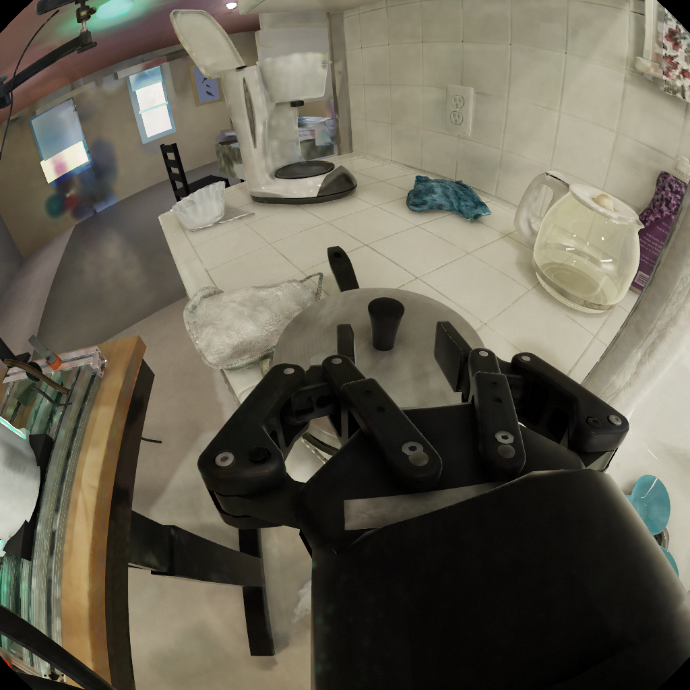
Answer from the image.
Prompt: Which is the closer of the two, the pot @ (348, 273) or the blue cloth @ (430, 197)?
Response: pot

Prompt: Identify whichever of the white paper filter @ (210, 197) and the grey cloth @ (234, 314) lies farther from the camera.
Response: white paper filter

Prompt: What's the z-distance of the glass coffee carafe @ (583, 259) from the camera (m)? Just the number.
Response: 0.289

Prompt: Which is further off, the surface at (131, 471) or the coffee maker @ (253, 88)?
Response: coffee maker @ (253, 88)

